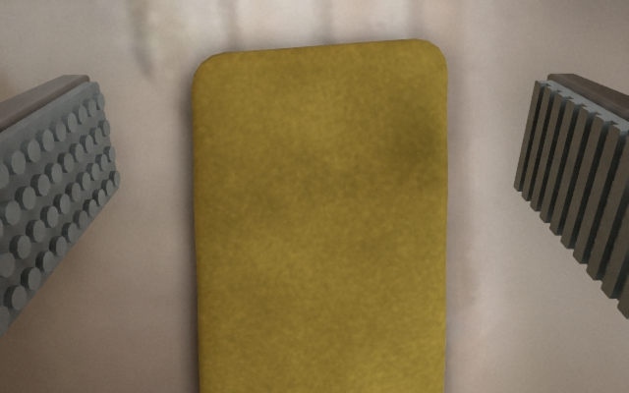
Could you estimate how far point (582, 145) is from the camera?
7.4 cm.

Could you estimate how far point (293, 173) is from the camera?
12.8 cm.

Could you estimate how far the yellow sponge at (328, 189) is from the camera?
12.9 cm.

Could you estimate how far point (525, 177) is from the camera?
9.3 cm.

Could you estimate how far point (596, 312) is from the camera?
14.6 cm.

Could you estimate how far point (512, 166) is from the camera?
14.2 cm.

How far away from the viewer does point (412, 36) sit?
13.9 cm.

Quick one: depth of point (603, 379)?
14.8 cm.

